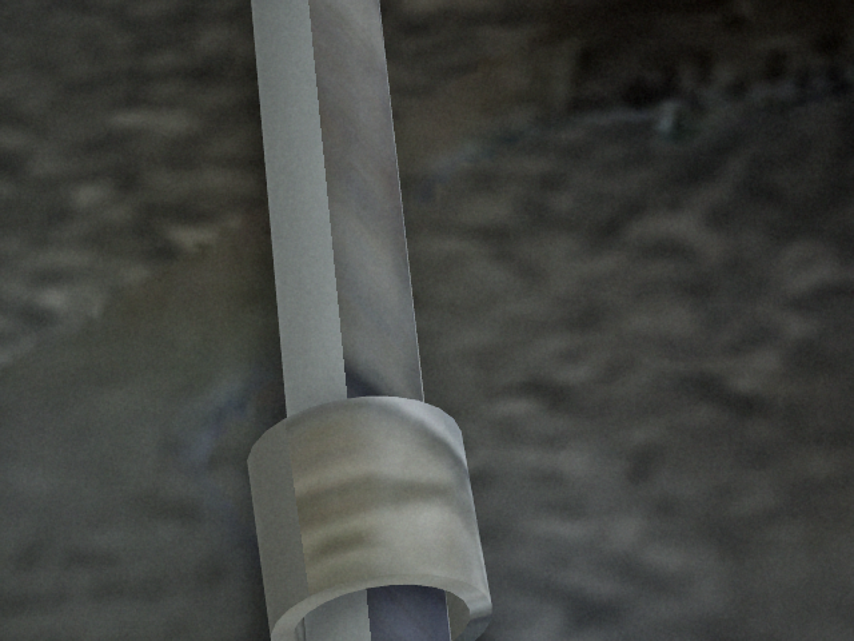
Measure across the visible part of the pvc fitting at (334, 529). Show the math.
Physical size ≈ 3.9 cm
Opposite edges: (257, 539), (474, 511)
Size in the image = √((474 - 257)² + (539 - 511)²) = 219 px
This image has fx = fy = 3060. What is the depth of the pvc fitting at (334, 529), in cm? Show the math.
Distance = focal length × physical size / size in the image = 3060 × 3.9 / 219 = 54.5 cm
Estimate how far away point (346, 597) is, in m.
0.538
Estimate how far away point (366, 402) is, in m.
0.546
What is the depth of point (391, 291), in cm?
57.2
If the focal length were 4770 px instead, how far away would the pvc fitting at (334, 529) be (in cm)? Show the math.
Distance = focal length × physical size / size in the image = 4770 × 3.9 / 219 = 84.9 cm
